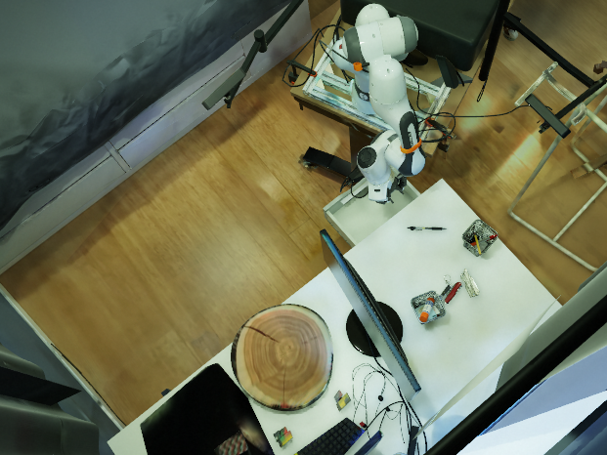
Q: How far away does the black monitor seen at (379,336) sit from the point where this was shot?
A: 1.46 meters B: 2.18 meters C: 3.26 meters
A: B
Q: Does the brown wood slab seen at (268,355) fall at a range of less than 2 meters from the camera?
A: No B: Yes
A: A
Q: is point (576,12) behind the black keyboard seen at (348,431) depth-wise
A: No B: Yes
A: B
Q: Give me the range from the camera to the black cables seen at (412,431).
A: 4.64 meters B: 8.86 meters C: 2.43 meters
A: C
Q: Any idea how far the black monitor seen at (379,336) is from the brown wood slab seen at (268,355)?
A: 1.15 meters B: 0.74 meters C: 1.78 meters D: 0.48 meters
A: D
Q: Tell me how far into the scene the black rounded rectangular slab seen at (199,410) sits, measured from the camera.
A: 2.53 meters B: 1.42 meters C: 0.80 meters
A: A
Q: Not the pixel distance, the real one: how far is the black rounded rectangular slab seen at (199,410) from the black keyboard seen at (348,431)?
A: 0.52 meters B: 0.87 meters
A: A
